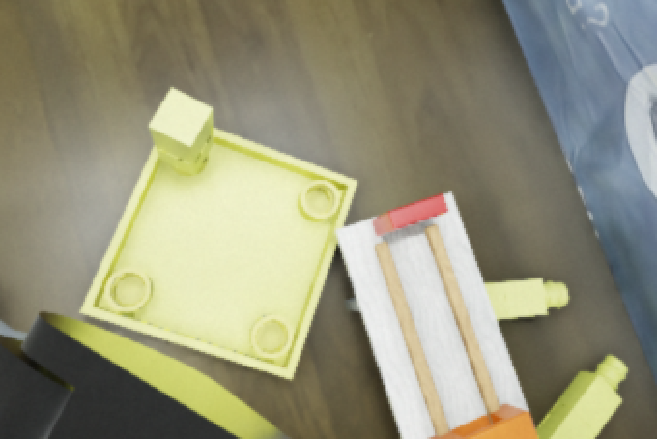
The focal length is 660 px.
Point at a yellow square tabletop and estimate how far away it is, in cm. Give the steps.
Location: (265, 271)
Edge pixels: (185, 346), (253, 143)
Size in pixels = √((253 − 185)² + (346 − 143)²) = 214 px
Actual size ≈ 16.1 cm
Distance from the camera = focal length × actual size ÷ size in pixels = 660 × 16.1 ÷ 214 = 49.7 cm
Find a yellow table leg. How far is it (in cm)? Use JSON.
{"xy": [503, 300], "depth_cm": 56.1}
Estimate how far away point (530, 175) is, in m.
0.628
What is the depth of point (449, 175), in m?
0.608
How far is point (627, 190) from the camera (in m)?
0.538
